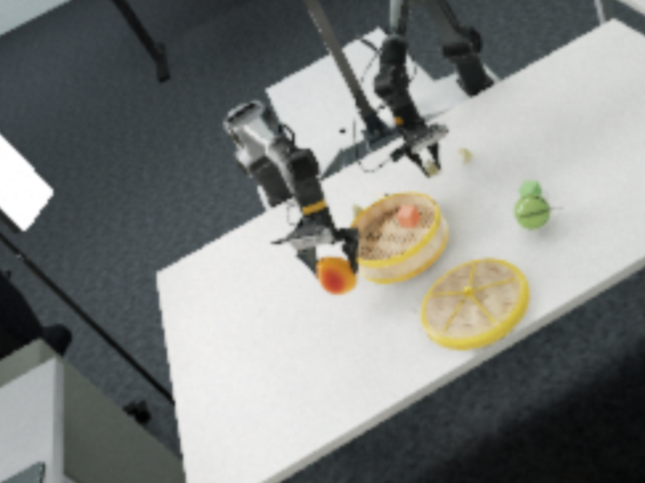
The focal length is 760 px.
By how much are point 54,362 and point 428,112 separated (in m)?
1.152

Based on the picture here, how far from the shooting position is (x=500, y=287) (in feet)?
4.643

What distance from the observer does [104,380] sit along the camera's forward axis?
3118 mm

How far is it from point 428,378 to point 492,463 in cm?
80.1

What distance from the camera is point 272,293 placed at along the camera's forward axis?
1.770m

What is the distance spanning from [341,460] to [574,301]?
1166 millimetres

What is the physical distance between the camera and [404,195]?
5.605ft

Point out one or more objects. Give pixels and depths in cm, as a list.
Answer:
- bamboo steamer lid (492, 290): 141.6 cm

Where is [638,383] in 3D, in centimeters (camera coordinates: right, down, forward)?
(87.7, 39.6, 198.7)

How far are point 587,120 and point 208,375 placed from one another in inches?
40.39

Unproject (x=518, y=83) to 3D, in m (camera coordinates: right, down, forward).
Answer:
(0.511, -0.413, 1.935)

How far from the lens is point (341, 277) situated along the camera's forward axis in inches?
60.12

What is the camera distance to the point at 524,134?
5.811ft

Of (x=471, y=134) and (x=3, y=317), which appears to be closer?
(x=471, y=134)

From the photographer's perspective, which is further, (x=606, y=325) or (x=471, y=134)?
(x=606, y=325)

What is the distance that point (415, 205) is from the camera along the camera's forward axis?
5.631 ft

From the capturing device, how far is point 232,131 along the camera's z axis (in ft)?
5.485
